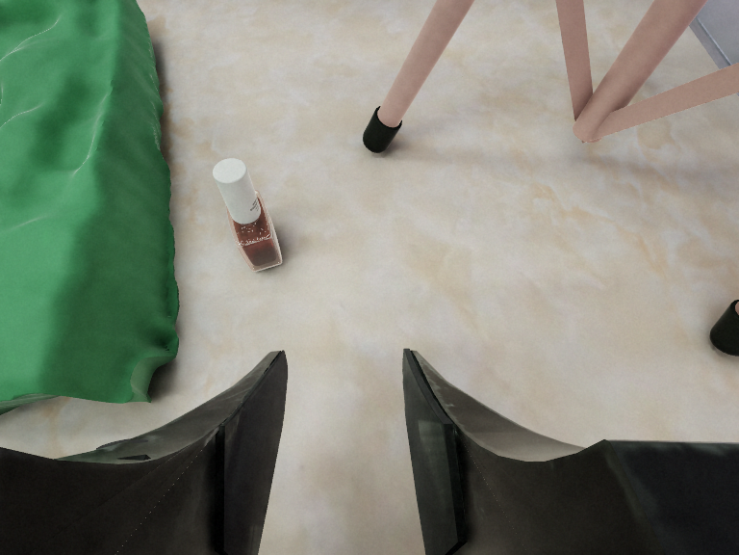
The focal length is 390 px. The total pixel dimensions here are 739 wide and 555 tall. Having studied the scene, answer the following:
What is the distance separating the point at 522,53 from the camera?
32.1 cm

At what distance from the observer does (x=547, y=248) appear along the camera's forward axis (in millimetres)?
238

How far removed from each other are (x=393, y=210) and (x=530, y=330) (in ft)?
0.35

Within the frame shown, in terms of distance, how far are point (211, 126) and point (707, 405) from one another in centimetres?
34.2

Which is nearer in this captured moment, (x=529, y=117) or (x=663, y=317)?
(x=663, y=317)

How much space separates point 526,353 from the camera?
0.686 feet

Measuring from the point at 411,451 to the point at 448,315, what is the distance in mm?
101

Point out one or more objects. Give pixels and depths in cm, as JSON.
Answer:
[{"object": "small bottle", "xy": [256, 251], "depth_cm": 20.7}, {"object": "pink music stand", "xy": [598, 119], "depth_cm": 22.3}, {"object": "white nail polish cap", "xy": [240, 190], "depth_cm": 18.3}]

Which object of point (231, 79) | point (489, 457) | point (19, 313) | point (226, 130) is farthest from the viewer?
point (231, 79)

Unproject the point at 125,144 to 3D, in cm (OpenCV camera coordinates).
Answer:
(-13.6, -7.5, 21.9)

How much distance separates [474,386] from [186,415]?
151mm

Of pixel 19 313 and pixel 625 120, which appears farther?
pixel 625 120

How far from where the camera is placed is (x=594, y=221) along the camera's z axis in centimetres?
24.8

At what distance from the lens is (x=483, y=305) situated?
0.725 ft

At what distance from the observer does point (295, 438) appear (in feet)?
0.62

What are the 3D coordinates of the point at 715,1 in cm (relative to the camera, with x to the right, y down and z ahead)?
(30.7, -24.5, 34.8)

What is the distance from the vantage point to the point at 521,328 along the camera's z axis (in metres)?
0.21

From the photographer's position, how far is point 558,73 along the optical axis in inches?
12.23
